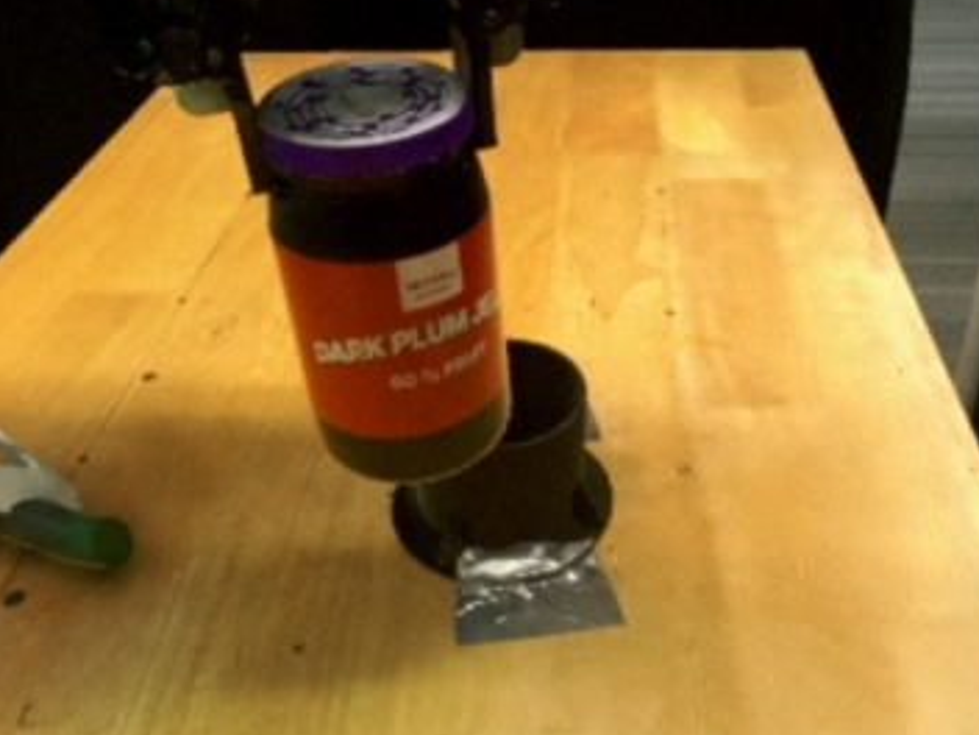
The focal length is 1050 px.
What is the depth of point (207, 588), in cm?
46.0
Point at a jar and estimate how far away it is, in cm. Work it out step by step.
Location: (387, 251)
Edge pixels: (292, 331), (500, 302)
Size in the image = √((500 − 292)² + (331 − 302)²) = 210 px
Real size ≈ 6.8 cm
Depth = focal length × real size ÷ size in the image = 1050 × 6.8 ÷ 210 = 34.0 cm
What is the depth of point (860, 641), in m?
0.430
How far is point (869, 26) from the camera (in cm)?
104.1
